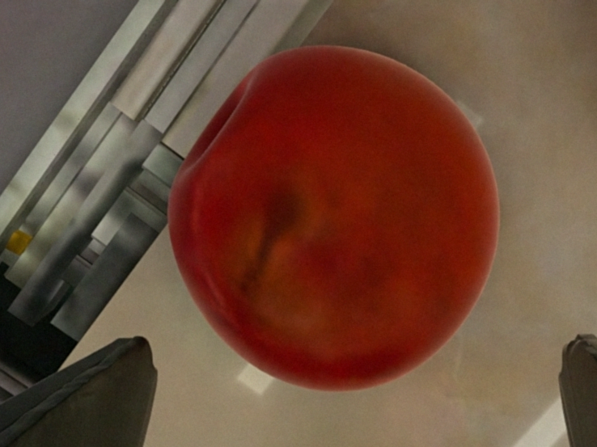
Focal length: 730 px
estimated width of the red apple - 3.0 inches.
